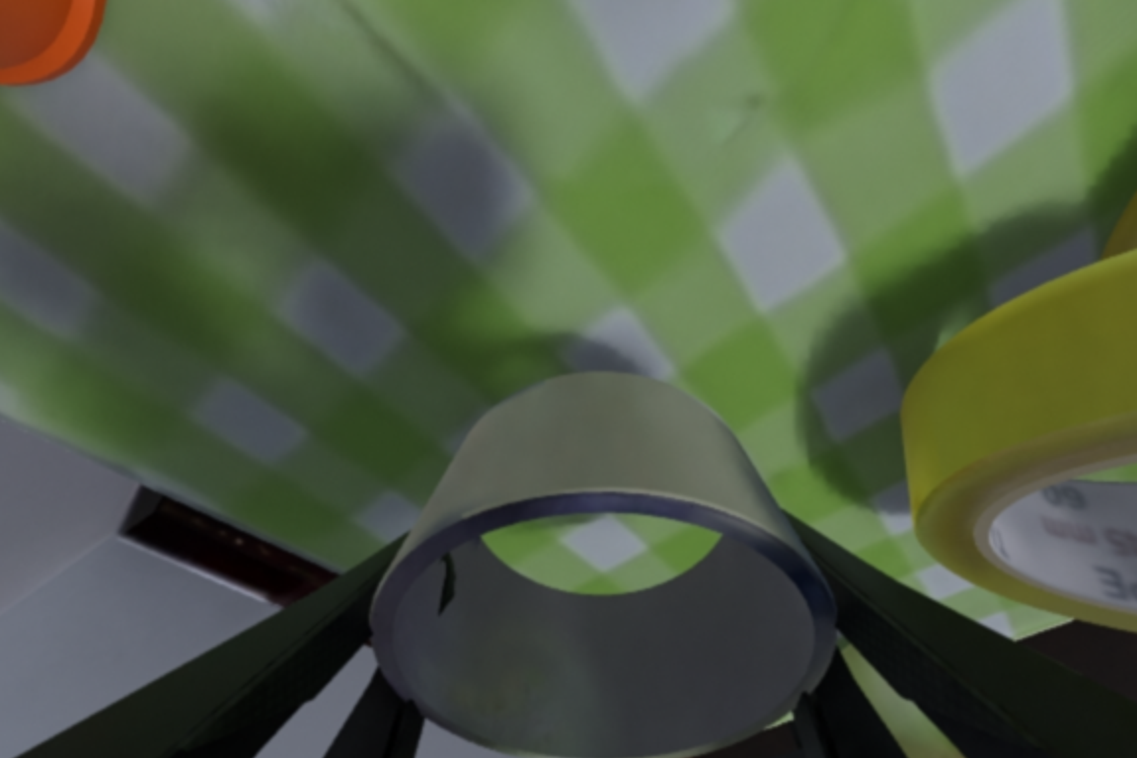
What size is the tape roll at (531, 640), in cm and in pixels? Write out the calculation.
True size ≈ 8.1 cm
Edge pixels: (438, 485), (799, 699)
Size in the image = √((799 - 438)² + (699 - 485)²) = 420 px
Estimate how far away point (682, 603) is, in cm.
11.2
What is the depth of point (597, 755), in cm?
8.8
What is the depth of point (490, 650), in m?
0.097
